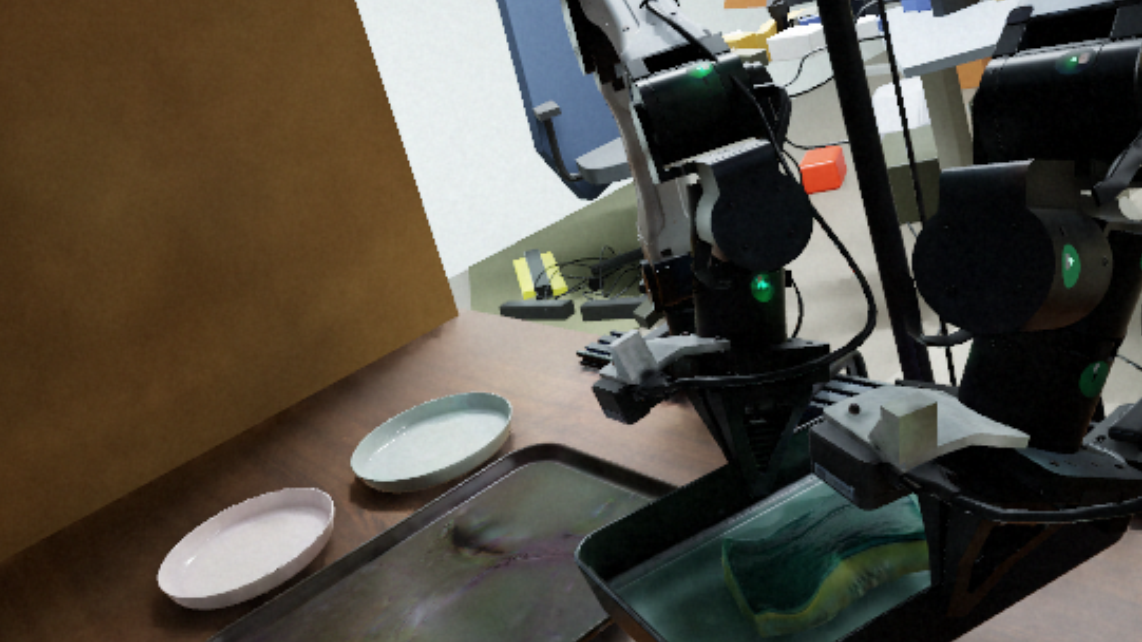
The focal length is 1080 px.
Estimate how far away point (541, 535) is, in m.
0.947
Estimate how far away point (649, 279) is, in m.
1.054
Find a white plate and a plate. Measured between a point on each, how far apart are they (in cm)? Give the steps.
White plate: pixel (239, 552), depth ≈ 110.5 cm
Plate: pixel (438, 436), depth ≈ 121.4 cm
Offset across the image ≈ 22.3 cm
Depth offset = 121.4 - 110.5 = 10.9 cm
Total distance = √(offset across the image² + depth offset²) = √(22.3² + 10.9²) = 24.8 cm
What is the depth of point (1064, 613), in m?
0.667
